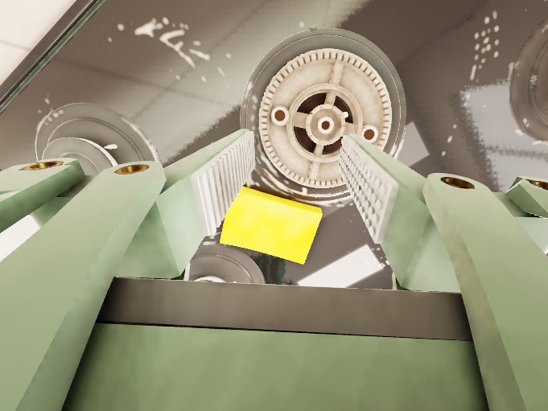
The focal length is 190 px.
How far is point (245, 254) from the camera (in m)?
0.28
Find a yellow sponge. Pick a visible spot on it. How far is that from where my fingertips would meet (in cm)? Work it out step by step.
Where the fingertips would meet: pixel (296, 149), depth ≈ 11.9 cm
Yellow sponge: pixel (271, 219), depth ≈ 24.6 cm
Ahead = object depth − fingertip depth = 24.6 − 11.9 = 12.7 cm
Right of the fingertips ≈ -3.1 cm
Down from the fingertips ≈ 6.7 cm
Total distance = √(ahead² + right² + down²) = √(12.7² + (-3.1)² + 6.7²) = 14.7 cm
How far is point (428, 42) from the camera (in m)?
0.20
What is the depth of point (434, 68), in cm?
21.1
